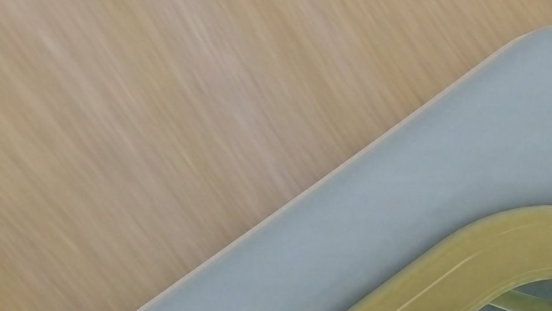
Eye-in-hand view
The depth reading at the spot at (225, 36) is 213 millimeters.
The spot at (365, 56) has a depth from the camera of 214 millimeters.
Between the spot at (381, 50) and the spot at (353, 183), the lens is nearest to the spot at (353, 183).
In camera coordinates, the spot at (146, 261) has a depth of 210 millimeters.
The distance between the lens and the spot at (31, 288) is 209 millimeters.
